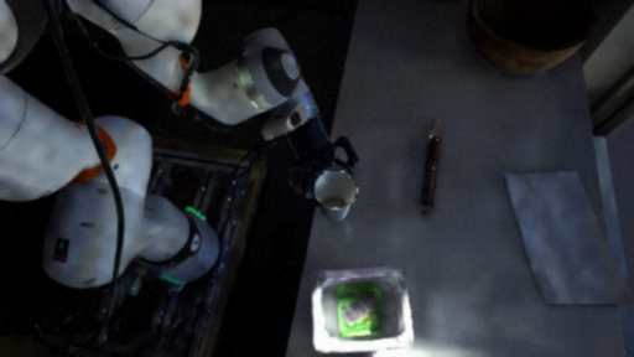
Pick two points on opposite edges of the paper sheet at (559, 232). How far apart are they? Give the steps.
True size ~ 29.9 cm
Endpoints: (533, 172), (590, 303)
Size in the image = sqrt((590 - 533)**2 + (303 - 172)**2) = 143 px
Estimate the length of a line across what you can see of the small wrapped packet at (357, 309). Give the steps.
True size ~ 7.4 cm
Endpoints: (344, 319), (375, 298)
Size in the image = sqrt((375 - 344)**2 + (319 - 298)**2) = 37 px
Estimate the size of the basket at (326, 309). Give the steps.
True size ~ 18.4 cm
Endpoints: (312, 313), (409, 306)
Size in the image = sqrt((409 - 312)**2 + (313 - 306)**2) = 97 px
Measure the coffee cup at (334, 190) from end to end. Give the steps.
True size ~ 9.7 cm
Endpoints: (322, 212), (345, 172)
Size in the image = sqrt((345 - 322)**2 + (212 - 172)**2) = 46 px
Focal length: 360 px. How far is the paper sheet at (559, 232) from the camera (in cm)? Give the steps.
Depth = focal length * true size / size in the image = 360 * 29.9 / 143 = 75.3 cm
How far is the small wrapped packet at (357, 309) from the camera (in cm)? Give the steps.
Depth = focal length * true size / size in the image = 360 * 7.4 / 37 = 72.0 cm
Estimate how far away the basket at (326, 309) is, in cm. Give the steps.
Depth = focal length * true size / size in the image = 360 * 18.4 / 97 = 68.3 cm
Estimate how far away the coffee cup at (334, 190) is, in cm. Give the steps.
Depth = focal length * true size / size in the image = 360 * 9.7 / 46 = 75.9 cm
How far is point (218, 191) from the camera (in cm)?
93.9
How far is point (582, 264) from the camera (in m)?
0.76
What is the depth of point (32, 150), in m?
0.36
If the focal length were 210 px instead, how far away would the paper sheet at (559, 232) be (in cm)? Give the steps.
Depth = focal length * true size / size in the image = 210 * 29.9 / 143 = 43.9 cm
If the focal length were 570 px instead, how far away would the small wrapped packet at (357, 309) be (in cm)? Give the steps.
Depth = focal length * true size / size in the image = 570 * 7.4 / 37 = 114.0 cm
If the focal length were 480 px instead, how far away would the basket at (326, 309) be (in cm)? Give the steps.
Depth = focal length * true size / size in the image = 480 * 18.4 / 97 = 91.1 cm
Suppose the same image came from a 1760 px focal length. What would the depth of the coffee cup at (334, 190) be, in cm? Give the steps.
Depth = focal length * true size / size in the image = 1760 * 9.7 / 46 = 371.1 cm
